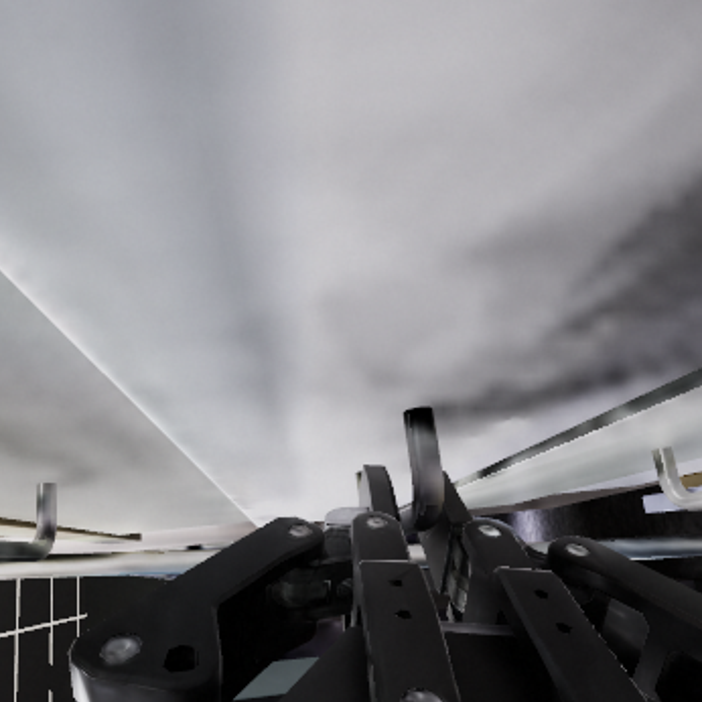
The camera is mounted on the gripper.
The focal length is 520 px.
Looking at the spot at pixel 124,238 and the spot at pixel 153,558, the one further back is the spot at pixel 153,558.
Of the spot at pixel 447,228 and the spot at pixel 506,339, the lower depth value goes to the spot at pixel 447,228.
The spot at pixel 502,266 appears at a camera distance of 7.5 cm.
Looking through the camera, the spot at pixel 80,65 is about 3.9 cm away.
The spot at pixel 179,157 is at a depth of 4.8 cm.
